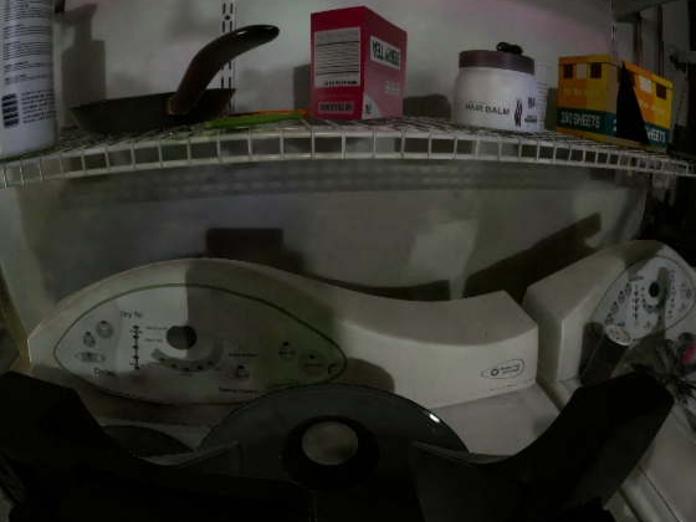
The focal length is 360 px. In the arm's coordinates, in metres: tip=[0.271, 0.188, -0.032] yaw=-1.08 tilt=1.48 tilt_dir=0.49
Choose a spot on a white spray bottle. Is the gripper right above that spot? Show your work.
White spray bottle: at (20, 76)
Spot straight below the gripper: (325, 480)
Gap right in the picture ~ -0.295 m
Gap up in the picture ~ 0.176 m
Picture right, in the arm's axes = (cos(yaw), sin(yaw)) = (cos(-1.08), sin(-1.08)) = (0.471, -0.882)
Picture up, in the arm's axes = (-sin(yaw), cos(yaw)) = (0.882, 0.471)
Move = gap right * picture right + gap up * picture up = -0.295 * (0.471, -0.882) + 0.176 * (0.882, 0.471) = (0.016, 0.343) m
New position = tip + move = (0.271, 0.188) + (0.016, 0.343) = (0.287, 0.531) m
Length of the move = sqrt(0.016**2 + 0.343**2) = 0.343 m
Lined up (within 0.02 m)? 0.343 >= 0.02, so no
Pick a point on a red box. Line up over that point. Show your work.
Red box: at (375, 50)
Spot straight below the gripper: (325, 480)
Gap right in the picture ~ 0.053 m
Gap up in the picture ~ 0.311 m
Picture right, in the arm's axes = (cos(yaw), sin(yaw)) = (cos(-1.08), sin(-1.08)) = (0.471, -0.882)
Picture up, in the arm's axes = (-sin(yaw), cos(yaw)) = (0.882, 0.471)
Move = gap right * picture right + gap up * picture up = 0.053 * (0.471, -0.882) + 0.311 * (0.882, 0.471) = (0.299, 0.100) m
New position = tip + move = (0.271, 0.188) + (0.299, 0.100) = (0.570, 0.288) m
Length of the move = sqrt(0.299**2 + 0.100**2) = 0.315 m
Already lined up (within 0.02 m)? 0.315 >= 0.02, so no
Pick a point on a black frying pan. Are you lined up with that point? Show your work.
Black frying pan: at (210, 107)
Spot straight below the gripper: (325, 480)
Gap right in the picture ~ -0.118 m
Gap up in the picture ~ 0.264 m
Picture right, in the arm's axes = (cos(yaw), sin(yaw)) = (cos(-1.08), sin(-1.08)) = (0.471, -0.882)
Picture up, in the arm's axes = (-sin(yaw), cos(yaw)) = (0.882, 0.471)
Move = gap right * picture right + gap up * picture up = -0.118 * (0.471, -0.882) + 0.264 * (0.882, 0.471) = (0.177, 0.228) m
New position = tip + move = (0.271, 0.188) + (0.177, 0.228) = (0.448, 0.416) m
Length of the move = sqrt(0.177**2 + 0.228**2) = 0.289 m
Lined up (within 0.02 m)? 0.289 >= 0.02, so no
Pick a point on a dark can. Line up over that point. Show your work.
Dark can: at (598, 372)
Spot straight below the gripper: (325, 480)
Gap right in the picture ~ 0.355 m
Gap up in the picture ~ 0.161 m
Picture right, in the arm's axes = (cos(yaw), sin(yaw)) = (cos(-1.08), sin(-1.08)) = (0.471, -0.882)
Picture up, in the arm's axes = (-sin(yaw), cos(yaw)) = (0.882, 0.471)
Move = gap right * picture right + gap up * picture up = 0.355 * (0.471, -0.882) + 0.161 * (0.882, 0.471) = (0.309, -0.237) m
New position = tip + move = (0.271, 0.188) + (0.309, -0.237) = (0.580, -0.049) m
Length of the move = sqrt(0.309**2 + (-0.237)**2) = 0.389 m
Already lined up (within 0.02 m)? 0.389 >= 0.02, so no
